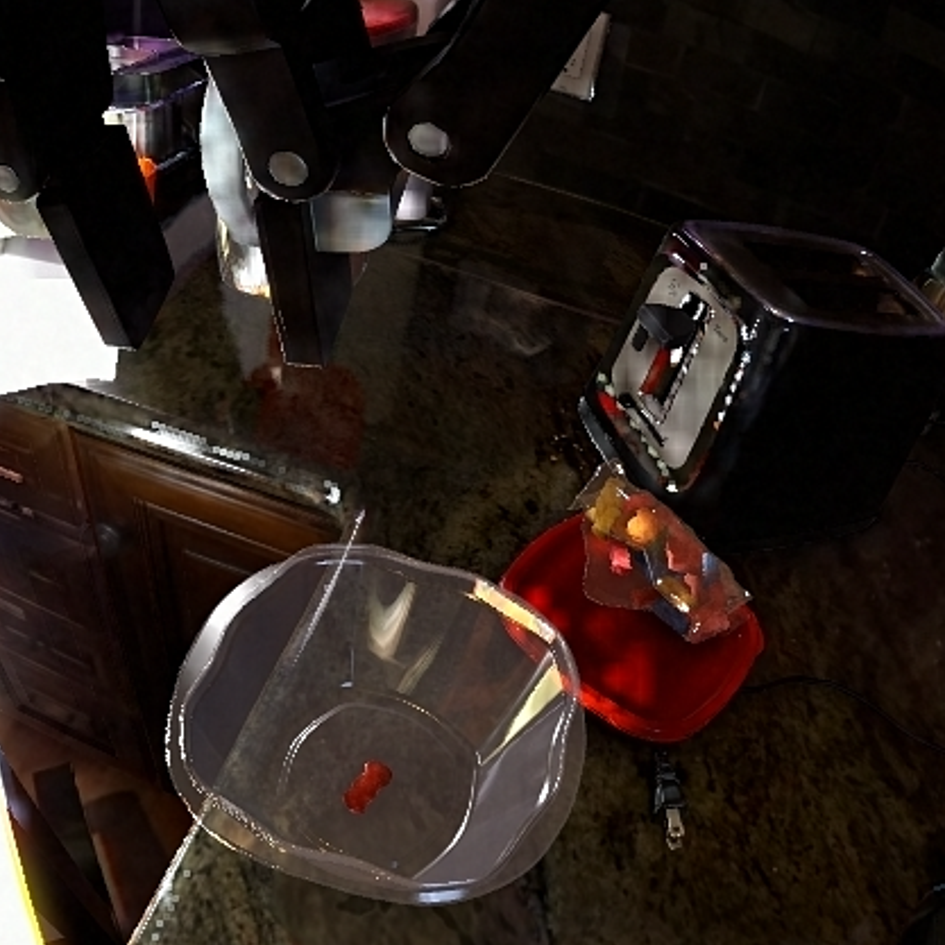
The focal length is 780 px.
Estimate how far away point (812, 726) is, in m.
0.440
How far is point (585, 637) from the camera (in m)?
0.452
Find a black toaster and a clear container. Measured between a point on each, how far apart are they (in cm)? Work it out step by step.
Black toaster: at (742, 438), depth ≈ 44.8 cm
Clear container: at (302, 651), depth ≈ 39.4 cm
Gap in the image plane ≈ 29.2 cm
Depth gap = 44.8 - 39.4 = 5.4 cm
Straight-line distance = √(gap in the image plane² + depth gap²) = √(29.2² + 5.4²) = 29.7 cm
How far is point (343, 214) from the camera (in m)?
0.101
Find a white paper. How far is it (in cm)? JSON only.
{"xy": [19, 345], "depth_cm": 58.6}
